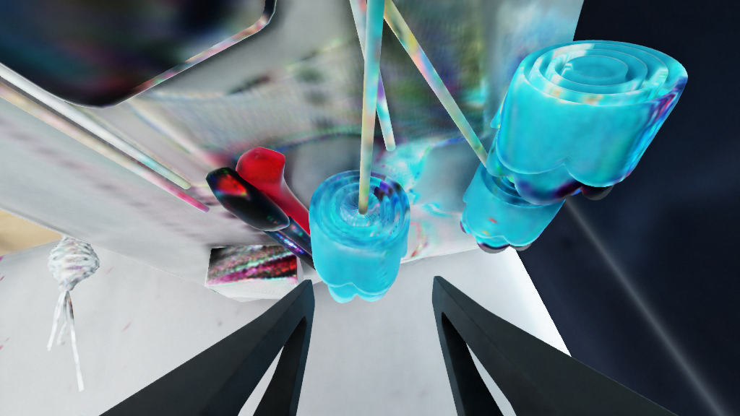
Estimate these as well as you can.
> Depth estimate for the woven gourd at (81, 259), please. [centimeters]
It's about 27.9 cm away.
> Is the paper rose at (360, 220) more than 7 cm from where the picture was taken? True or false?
True.
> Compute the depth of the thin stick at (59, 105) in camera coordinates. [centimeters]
8.0 cm, roughly.
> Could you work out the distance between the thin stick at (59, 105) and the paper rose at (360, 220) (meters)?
Roughly 0.105 m.
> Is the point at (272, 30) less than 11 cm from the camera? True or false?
True.
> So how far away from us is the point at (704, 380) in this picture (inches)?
Roughly 4.5 in.
